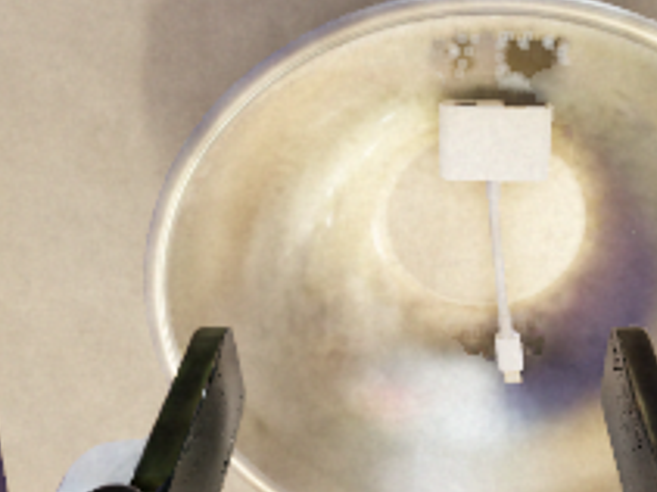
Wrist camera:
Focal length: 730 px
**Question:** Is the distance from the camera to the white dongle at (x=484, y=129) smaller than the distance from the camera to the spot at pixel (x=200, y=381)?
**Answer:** no

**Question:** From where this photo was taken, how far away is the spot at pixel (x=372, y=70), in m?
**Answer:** I'd estimate 0.225 metres.

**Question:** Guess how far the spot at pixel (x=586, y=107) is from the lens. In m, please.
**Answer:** Around 0.233 metres.

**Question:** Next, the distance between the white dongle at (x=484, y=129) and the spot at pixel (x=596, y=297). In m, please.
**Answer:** Approximately 0.087 metres.

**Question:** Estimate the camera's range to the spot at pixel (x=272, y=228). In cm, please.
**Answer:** 26.1 centimetres or so.

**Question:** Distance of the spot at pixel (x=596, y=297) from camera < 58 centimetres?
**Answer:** yes

